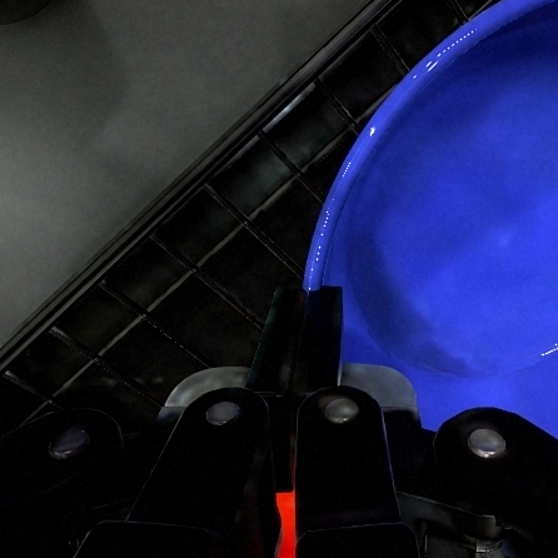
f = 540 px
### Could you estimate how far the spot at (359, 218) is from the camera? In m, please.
0.149 m.

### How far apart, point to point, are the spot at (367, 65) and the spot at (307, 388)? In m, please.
0.168 m.

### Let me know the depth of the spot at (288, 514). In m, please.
0.264 m.

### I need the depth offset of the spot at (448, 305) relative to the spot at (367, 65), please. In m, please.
-0.046 m.

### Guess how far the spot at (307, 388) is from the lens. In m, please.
0.081 m.

